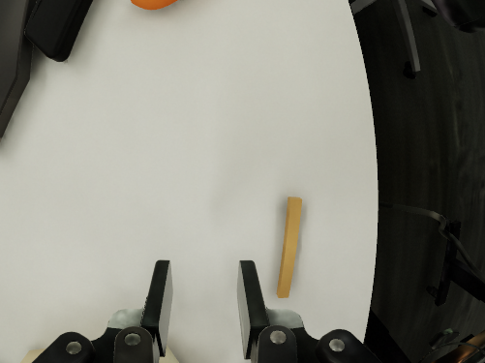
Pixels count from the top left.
Distance and direction, both horizontal and vertical, from the gripper's aim to the thin tan stick at (x=286, y=280)? Answer in a sentence.
To point right at the thin tan stick at (x=286, y=280), I need to shift 4.8 cm right and 2.6 cm down.
gripper-frame offset to the grey elongated block at (x=10, y=49)? Answer in a sentence.
The move that takes the tool tip to the grey elongated block at (x=10, y=49), in its own frame, is 11.5 cm left, 11.3 cm up and 4.8 cm forward.
Along the tool's pointing axis, how far past the tip is the thin tan stick at (x=286, y=280)? Answer in a sentence.
In the pointing direction, the distance still to close between the jaws and the thin tan stick at (x=286, y=280) is 2.4 cm.
Estimate how far pixel (x=105, y=93) sits to the left or right of the gripper tips. Answer in a sentence.
The left-right offset of pixel (x=105, y=93) with respect to the end effector is 5.6 cm left.
